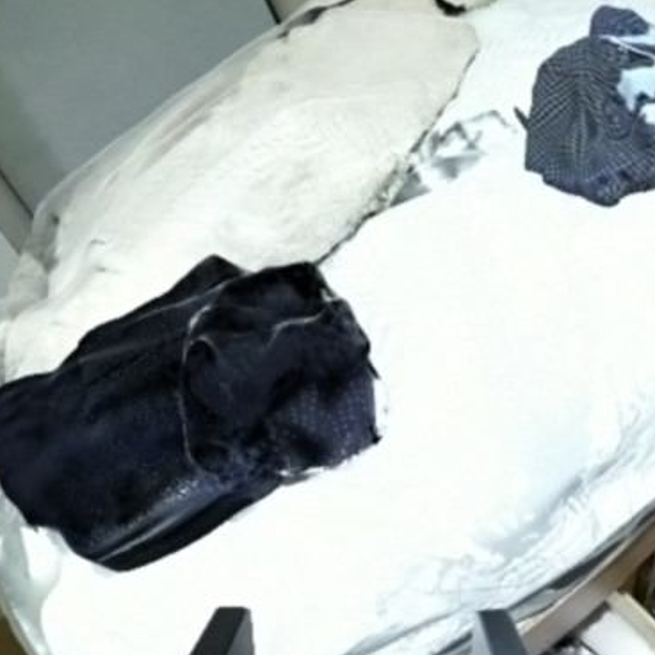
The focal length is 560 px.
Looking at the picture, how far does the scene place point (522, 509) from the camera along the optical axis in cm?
34.3

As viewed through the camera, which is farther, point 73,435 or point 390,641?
point 73,435

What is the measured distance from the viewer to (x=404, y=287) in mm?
504

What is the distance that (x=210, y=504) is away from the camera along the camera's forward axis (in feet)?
1.25

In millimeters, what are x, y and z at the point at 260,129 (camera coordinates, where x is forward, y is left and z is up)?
(593, 77, 221)

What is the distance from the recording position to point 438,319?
455 millimetres

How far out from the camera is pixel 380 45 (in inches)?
35.37

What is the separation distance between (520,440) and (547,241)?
0.646ft

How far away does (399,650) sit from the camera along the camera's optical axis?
1.168 ft

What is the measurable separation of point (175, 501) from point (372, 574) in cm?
14.1

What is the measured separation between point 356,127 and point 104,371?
38.6cm

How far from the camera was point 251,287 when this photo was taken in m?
0.47

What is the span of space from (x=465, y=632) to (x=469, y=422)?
0.16m

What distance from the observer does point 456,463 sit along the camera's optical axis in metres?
0.37

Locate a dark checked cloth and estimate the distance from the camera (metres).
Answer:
[620,121], 0.487 metres

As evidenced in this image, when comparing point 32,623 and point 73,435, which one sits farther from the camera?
point 32,623

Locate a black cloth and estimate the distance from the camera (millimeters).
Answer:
(289,394), 402 millimeters

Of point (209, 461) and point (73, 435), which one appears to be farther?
point (73, 435)

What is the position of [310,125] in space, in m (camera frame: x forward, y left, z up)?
(0.580, 0.021, 0.220)
